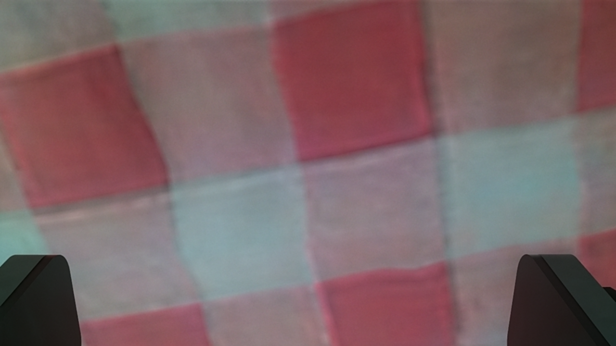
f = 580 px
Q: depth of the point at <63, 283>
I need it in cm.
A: The point at <63, 283> sits about 9.0 cm away.
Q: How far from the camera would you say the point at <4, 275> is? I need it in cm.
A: Roughly 8.2 cm.
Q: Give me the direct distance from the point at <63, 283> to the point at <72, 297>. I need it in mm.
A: I'd say 5 mm.
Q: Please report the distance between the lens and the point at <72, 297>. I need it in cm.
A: Looks like 9.4 cm.
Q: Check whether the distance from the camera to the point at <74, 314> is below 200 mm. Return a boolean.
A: true
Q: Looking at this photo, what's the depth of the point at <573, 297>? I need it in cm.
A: Looks like 7.7 cm.
